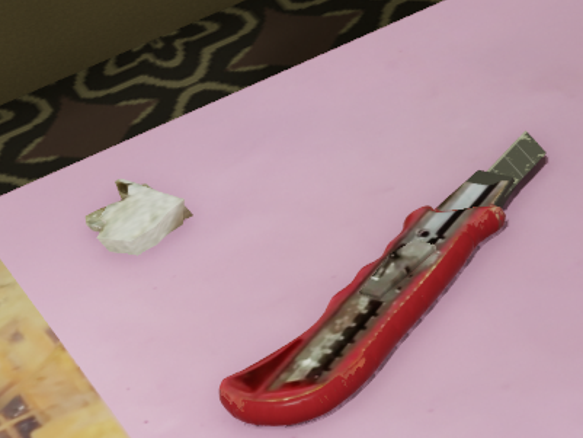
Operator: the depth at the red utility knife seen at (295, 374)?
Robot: 1.15 m.
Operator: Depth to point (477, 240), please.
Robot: 1.21 m.
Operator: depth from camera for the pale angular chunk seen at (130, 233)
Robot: 1.26 m.
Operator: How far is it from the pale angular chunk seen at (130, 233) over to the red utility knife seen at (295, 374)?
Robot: 0.14 m.
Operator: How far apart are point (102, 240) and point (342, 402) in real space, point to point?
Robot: 0.17 m.
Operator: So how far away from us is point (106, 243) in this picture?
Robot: 1.26 m.
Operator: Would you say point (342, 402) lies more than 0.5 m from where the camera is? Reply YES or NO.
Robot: YES.
